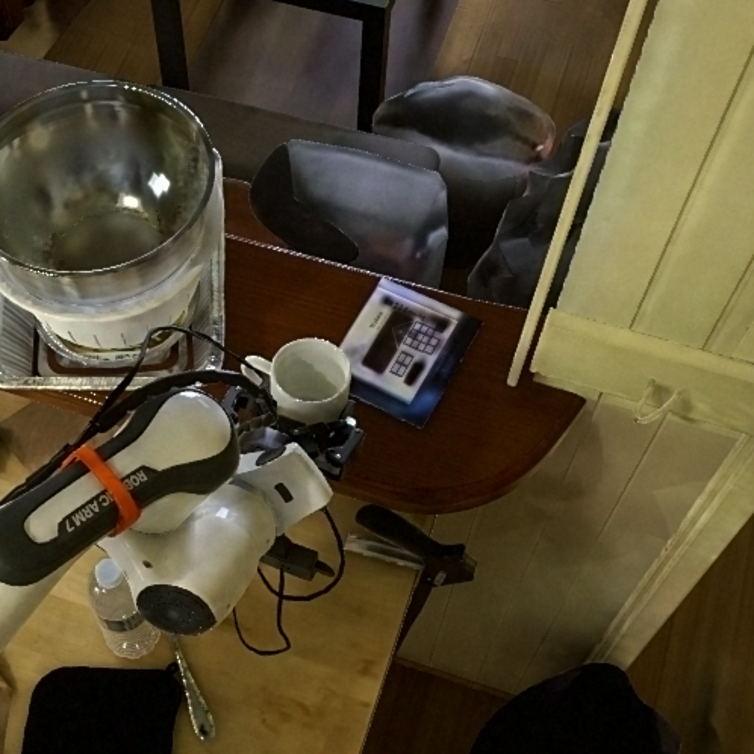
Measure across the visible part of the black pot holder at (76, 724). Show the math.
Physical size: about 16.5 cm
Edges: (24, 729), (172, 740)
Size in the image = sqrt((172 - 24)^2 + (740 - 729)^2) = 148 px
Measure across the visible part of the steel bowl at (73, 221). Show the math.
Physical size: about 25.5 cm
Edges: (10, 274), (181, 103)
Size in the image = sqrt((181 - 10)^2 + (274 - 103)^2) = 242 px
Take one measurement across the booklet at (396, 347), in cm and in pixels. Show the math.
Physical size: about 13.0 cm
Edges: (351, 325), (452, 376)
Size in the image = sqrt((452 - 351)^2 + (376 - 325)^2) = 113 px
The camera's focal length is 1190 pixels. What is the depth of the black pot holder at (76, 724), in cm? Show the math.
Distance = focal length * physical size / size in the image = 1190 * 16.5 / 148 = 132.7 cm
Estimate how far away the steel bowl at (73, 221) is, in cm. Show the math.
Distance = focal length * physical size / size in the image = 1190 * 25.5 / 242 = 125.4 cm
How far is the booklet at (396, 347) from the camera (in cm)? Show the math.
Distance = focal length * physical size / size in the image = 1190 * 13.0 / 113 = 136.9 cm
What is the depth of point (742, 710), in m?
2.202
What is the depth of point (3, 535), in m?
0.863
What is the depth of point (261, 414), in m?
1.203
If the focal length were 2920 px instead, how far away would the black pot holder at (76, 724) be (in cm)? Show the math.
Distance = focal length * physical size / size in the image = 2920 * 16.5 / 148 = 325.5 cm
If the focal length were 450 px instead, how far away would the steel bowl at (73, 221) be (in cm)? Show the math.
Distance = focal length * physical size / size in the image = 450 * 25.5 / 242 = 47.4 cm
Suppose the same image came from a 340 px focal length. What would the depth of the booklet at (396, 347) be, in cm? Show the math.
Distance = focal length * physical size / size in the image = 340 * 13.0 / 113 = 39.1 cm
